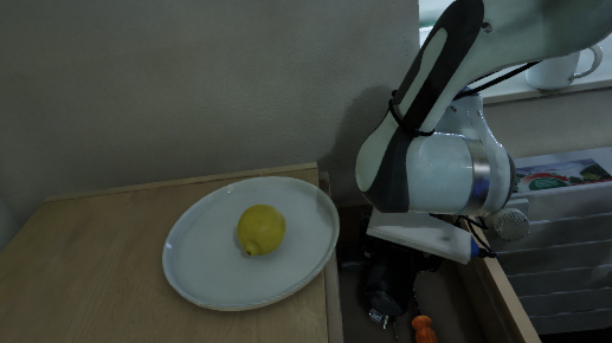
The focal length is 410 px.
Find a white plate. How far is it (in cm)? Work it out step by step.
Location: (194, 247)
Edges: (164, 272), (338, 214)
Apparent size = sqrt((338 - 164)^2 + (272 - 214)^2) = 183 px
True size ≈ 26.3 cm
Distance = focal length * true size / apparent size = 410 * 26.3 / 183 = 58.9 cm
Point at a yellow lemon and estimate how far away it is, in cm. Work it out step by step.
Location: (262, 226)
Edges: (261, 204), (261, 255)
Apparent size = 255 - 204 = 51 px
True size ≈ 6.8 cm
Distance = focal length * true size / apparent size = 410 * 6.8 / 51 = 54.7 cm
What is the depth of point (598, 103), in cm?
83.0
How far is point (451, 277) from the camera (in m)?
0.717
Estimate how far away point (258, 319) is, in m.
0.507
